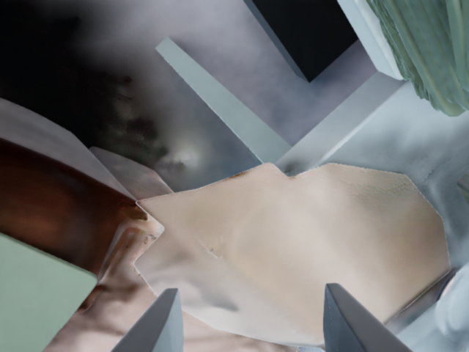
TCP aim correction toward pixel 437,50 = 10.6 cm to the right; 1.0 cm up
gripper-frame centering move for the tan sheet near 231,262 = 0.5 cm to the left; 18.1 cm down
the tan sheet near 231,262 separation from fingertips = 30.4 cm
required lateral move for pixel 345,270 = right
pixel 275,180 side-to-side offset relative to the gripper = 3.0 cm to the right
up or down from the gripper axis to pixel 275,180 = down
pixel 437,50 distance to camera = 27.3 cm
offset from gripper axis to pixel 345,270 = 10.0 cm to the right; 21.9 cm down
